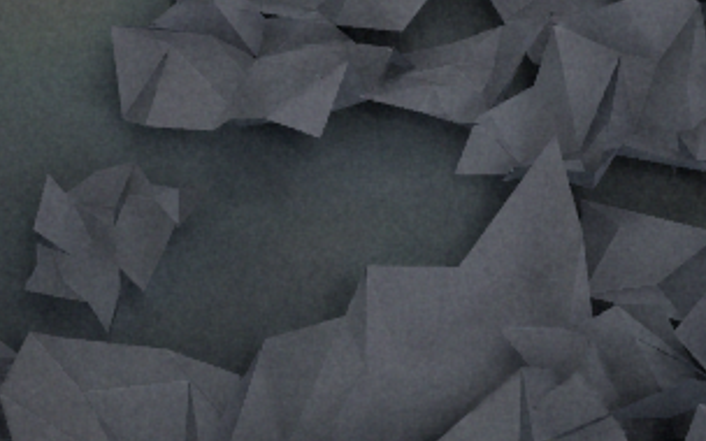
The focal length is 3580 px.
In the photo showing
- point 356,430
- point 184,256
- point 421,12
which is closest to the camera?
point 356,430

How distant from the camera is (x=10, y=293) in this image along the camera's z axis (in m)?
0.575

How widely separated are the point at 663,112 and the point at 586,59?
1.6 centimetres

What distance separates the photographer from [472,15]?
0.619 meters

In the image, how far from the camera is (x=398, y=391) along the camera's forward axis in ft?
1.780

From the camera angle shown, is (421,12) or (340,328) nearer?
(340,328)

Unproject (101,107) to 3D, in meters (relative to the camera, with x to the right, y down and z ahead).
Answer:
(-0.043, -0.019, 0.606)

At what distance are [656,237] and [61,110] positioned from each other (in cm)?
10.5

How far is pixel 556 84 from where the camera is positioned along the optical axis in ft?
1.949

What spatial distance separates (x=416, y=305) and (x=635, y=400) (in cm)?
3.6

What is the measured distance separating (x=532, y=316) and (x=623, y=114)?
0.053 m

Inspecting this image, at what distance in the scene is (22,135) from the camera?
1.974ft

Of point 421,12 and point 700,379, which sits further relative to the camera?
point 421,12

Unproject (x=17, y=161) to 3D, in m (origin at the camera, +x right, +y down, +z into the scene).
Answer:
(-0.056, -0.010, 0.597)

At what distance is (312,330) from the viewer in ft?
1.788

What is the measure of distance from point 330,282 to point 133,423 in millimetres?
50

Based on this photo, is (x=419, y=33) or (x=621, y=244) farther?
(x=419, y=33)

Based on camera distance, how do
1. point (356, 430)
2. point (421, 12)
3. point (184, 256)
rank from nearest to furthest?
point (356, 430) < point (184, 256) < point (421, 12)

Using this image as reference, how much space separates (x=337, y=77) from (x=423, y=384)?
0.198 ft

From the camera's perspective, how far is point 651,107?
59.3cm

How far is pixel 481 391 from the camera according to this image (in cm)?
54.4

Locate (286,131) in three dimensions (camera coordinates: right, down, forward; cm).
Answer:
(-1.1, -1.5, 60.0)

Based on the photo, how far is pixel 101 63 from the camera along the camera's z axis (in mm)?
614
